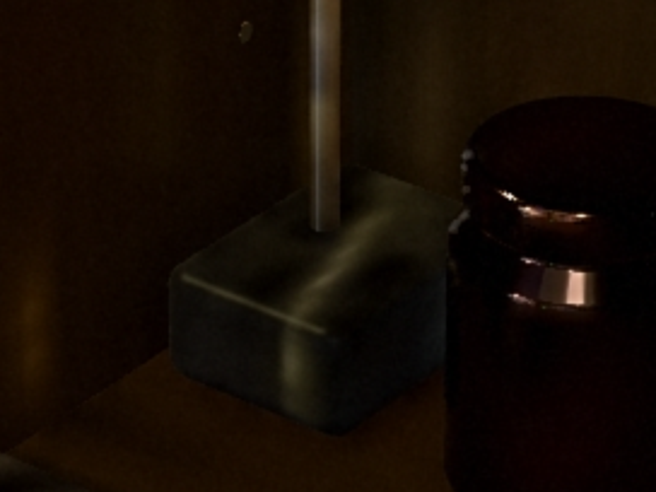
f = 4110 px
| camera depth of the spot at pixel (367, 454) (cm) | 92 |
| distance camera to the dark jar located at (563, 305) (cm) | 86 |
| the dark jar located at (563, 305)–the dark grey block located at (254, 334) distance (cm) | 9 |
| the spot at pixel (13, 396) camera depth (cm) | 92 |
| real distance the spot at pixel (601, 162) to the spot at pixel (367, 454) (cm) | 10 |
| the dark grey block located at (254, 334) camera distance (cm) | 92 |
| depth to the spot at pixel (165, 423) (cm) | 93 |
